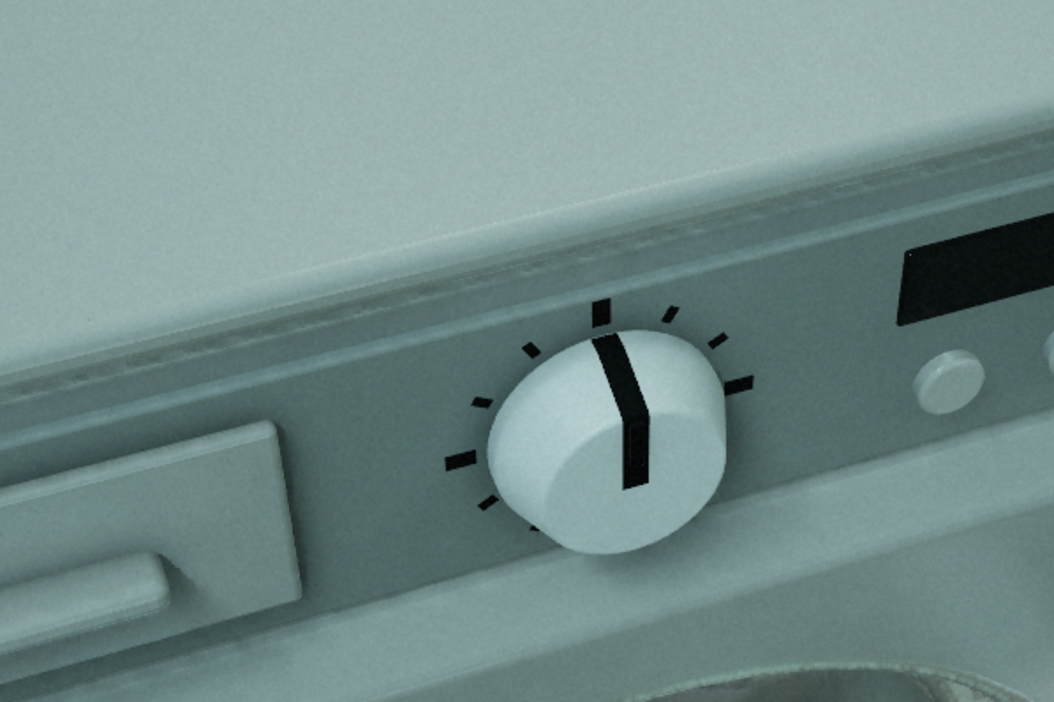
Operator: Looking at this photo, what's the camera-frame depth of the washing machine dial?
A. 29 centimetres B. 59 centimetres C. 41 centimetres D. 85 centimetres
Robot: C
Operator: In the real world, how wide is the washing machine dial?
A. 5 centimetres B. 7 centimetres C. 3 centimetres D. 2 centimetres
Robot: A
